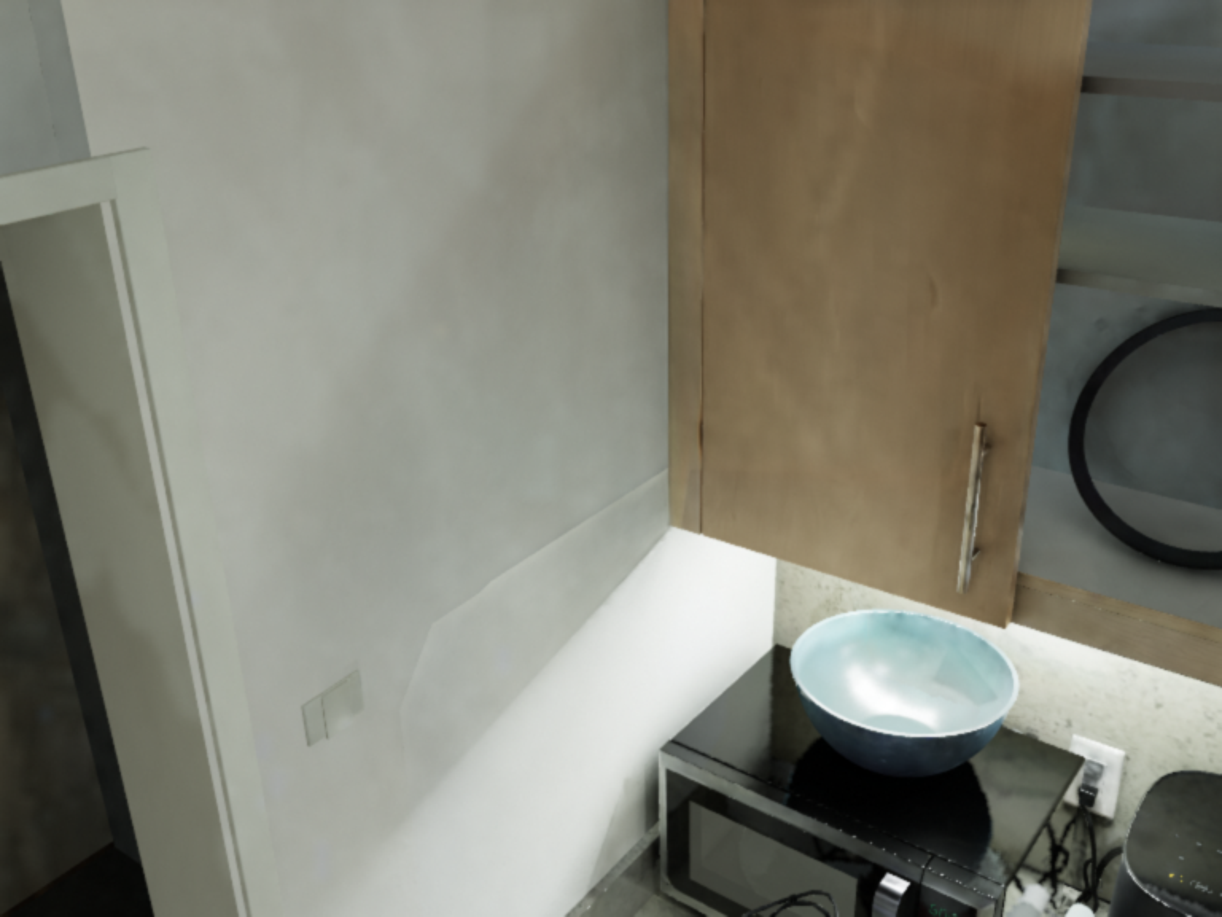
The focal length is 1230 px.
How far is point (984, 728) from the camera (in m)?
1.526
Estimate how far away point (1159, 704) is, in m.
1.634
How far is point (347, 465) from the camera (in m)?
1.127
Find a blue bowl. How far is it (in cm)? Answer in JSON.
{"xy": [904, 667], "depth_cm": 176.7}
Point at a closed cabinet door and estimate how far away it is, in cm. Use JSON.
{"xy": [944, 121], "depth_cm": 122.3}
